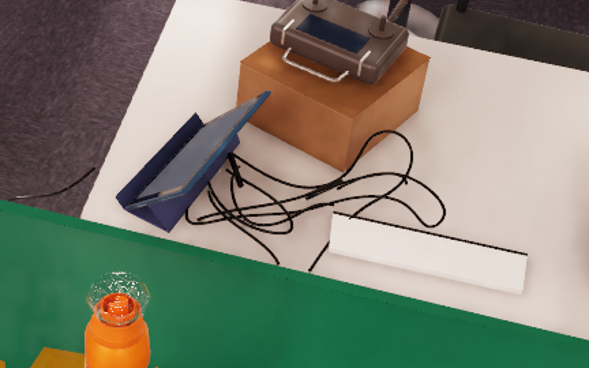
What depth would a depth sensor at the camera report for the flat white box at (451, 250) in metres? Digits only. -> 1.87
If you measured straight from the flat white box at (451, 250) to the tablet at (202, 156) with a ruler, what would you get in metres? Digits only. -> 0.38
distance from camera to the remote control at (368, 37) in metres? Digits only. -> 1.98
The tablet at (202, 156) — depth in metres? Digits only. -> 1.79
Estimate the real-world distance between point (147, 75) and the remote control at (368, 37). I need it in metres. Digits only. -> 0.37
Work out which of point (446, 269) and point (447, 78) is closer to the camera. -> point (446, 269)
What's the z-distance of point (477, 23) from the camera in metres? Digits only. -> 2.77
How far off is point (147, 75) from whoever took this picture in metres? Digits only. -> 2.10
